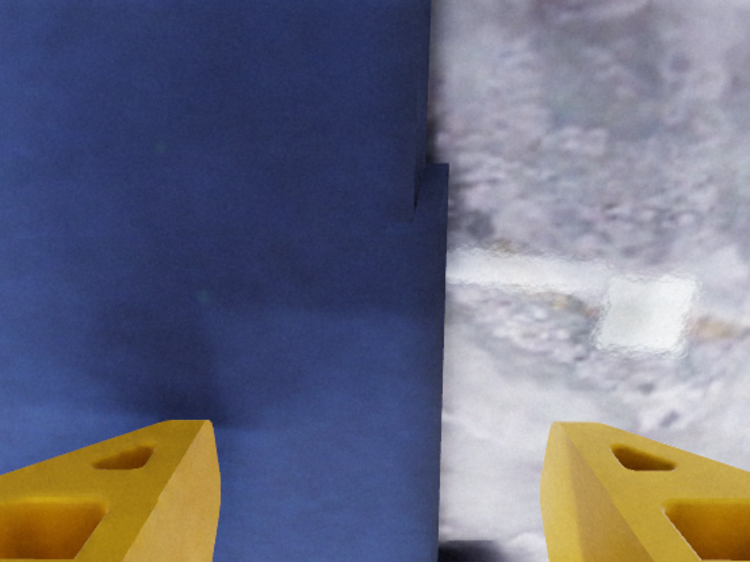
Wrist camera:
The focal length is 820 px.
Input: From the wrist camera, does pixel [729, 225] show up left or right of the gripper?
Output: Right
Input: Please estimate how far pixel [414, 423] lies ahead of the gripper tips along its pointing axis. In cm, please.
Output: 0.7 cm
Input: how far left-right is pixel [414, 423] relative to the hand
In cm, please.
Output: 0.4 cm right
Input: How much approach distance remains between the fingertips and pixel [729, 225]? In cm, please.
Output: 1.2 cm
